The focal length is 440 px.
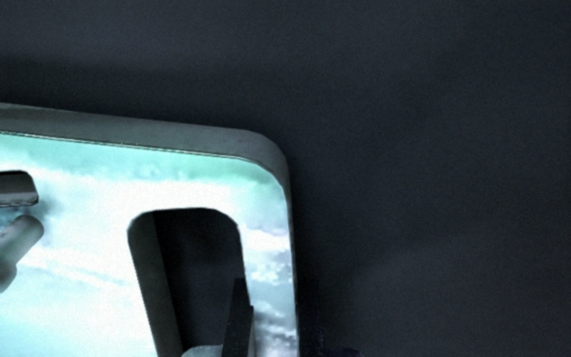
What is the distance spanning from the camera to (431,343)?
0.558 ft

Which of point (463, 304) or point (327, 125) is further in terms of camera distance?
point (463, 304)

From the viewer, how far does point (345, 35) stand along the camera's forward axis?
0.12 metres

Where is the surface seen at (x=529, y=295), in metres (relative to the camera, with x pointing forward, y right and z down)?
(0.161, 0.090, 0.043)

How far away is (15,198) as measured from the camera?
117 mm

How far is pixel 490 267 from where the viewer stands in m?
0.15

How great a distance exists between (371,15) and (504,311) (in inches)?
4.70

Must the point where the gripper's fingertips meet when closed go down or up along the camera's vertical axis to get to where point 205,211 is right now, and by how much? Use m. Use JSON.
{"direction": "up", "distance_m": 0.030}

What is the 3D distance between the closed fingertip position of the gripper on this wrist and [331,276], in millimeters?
23

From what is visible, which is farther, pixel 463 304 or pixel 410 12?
pixel 463 304

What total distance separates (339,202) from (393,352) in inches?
2.80

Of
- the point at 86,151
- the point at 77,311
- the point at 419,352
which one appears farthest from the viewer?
the point at 419,352

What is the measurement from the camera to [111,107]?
130 millimetres

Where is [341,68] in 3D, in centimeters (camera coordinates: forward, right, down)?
(12.6, 1.6, -3.2)

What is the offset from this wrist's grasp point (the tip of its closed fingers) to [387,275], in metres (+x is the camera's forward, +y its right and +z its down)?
(0.011, 0.039, -0.007)

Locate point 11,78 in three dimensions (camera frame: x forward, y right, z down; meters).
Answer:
(0.126, -0.079, -0.029)

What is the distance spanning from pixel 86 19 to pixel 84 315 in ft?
0.28

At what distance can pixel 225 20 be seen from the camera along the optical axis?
0.395 feet

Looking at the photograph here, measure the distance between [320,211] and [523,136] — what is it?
67 mm

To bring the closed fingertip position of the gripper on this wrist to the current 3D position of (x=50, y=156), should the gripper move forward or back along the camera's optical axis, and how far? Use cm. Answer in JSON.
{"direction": "back", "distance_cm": 3.7}

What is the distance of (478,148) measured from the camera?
13.7 centimetres

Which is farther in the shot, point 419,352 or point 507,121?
point 419,352

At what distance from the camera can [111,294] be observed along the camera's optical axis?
0.13m

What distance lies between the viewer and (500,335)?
16.9 centimetres

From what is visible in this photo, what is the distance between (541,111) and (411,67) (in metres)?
0.04

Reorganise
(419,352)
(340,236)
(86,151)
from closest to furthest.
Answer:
(86,151)
(340,236)
(419,352)

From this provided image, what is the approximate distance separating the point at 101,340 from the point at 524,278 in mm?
145
